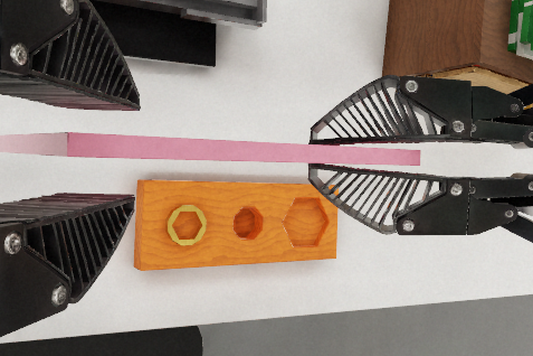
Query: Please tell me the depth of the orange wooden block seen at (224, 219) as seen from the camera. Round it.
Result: 0.45 m.
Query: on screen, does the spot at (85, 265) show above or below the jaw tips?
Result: Below.
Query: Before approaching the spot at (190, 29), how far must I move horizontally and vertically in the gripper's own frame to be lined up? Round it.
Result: Left by 0.05 m, then up by 0.10 m.
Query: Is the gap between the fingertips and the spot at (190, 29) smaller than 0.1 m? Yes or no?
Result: No.
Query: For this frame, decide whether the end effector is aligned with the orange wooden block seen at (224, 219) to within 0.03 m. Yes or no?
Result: No.
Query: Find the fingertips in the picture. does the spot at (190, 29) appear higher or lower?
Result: Higher.
